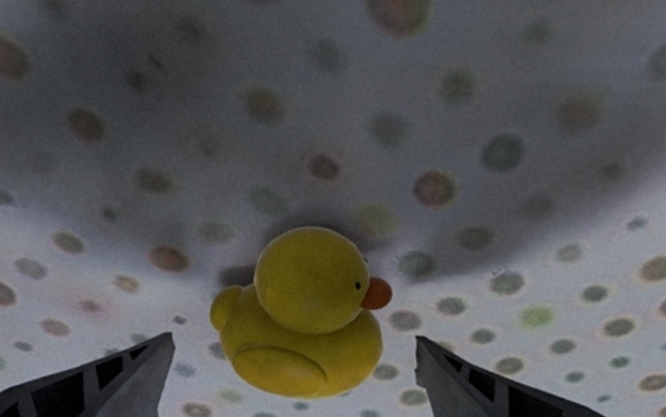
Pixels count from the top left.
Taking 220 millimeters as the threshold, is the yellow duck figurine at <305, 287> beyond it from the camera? No.
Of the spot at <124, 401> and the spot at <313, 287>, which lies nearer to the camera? The spot at <124, 401> is nearer the lens.
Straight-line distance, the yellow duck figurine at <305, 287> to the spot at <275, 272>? I'd say 7 millimeters.
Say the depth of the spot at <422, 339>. It's roughly 116 millimeters from the lens.
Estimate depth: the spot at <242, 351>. Close to 112 millimeters.
